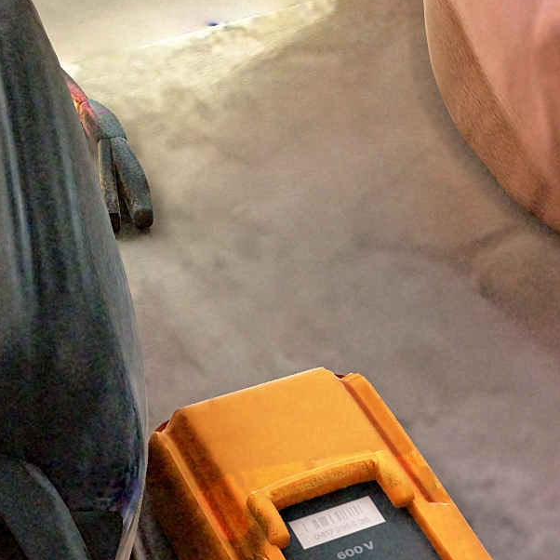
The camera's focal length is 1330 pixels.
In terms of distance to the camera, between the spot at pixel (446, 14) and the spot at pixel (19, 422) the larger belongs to the spot at pixel (446, 14).
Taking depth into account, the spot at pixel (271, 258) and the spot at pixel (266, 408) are 0.128 meters apart.
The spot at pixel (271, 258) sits 0.582 meters from the camera.
